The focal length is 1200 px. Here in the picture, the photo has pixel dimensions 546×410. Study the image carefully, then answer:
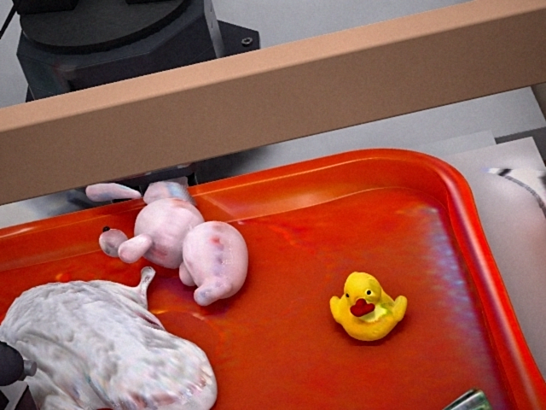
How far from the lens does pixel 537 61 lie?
260 mm

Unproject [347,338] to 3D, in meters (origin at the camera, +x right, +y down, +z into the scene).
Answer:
(0.035, 0.063, 0.562)

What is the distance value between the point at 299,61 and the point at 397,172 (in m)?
0.39

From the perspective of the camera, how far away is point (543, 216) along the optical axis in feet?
2.01

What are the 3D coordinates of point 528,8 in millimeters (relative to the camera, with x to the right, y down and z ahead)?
(54, -41, 252)

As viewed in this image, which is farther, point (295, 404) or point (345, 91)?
point (295, 404)

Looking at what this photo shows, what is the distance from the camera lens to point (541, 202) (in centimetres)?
62.0

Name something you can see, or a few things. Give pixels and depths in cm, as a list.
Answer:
- yellow duck (361,289): 54.2 cm
- pink plush animal (165,216): 60.9 cm

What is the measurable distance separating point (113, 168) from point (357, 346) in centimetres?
31.0

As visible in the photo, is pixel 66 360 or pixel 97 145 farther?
pixel 66 360

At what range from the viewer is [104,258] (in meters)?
0.64

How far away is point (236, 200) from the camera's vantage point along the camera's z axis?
648 mm

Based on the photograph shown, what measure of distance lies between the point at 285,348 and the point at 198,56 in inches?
7.14

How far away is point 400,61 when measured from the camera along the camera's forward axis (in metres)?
0.26

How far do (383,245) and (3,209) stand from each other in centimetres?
24.3

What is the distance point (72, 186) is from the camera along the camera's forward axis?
0.27 meters

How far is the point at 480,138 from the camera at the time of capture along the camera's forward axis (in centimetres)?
67.4

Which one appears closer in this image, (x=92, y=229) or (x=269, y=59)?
(x=269, y=59)
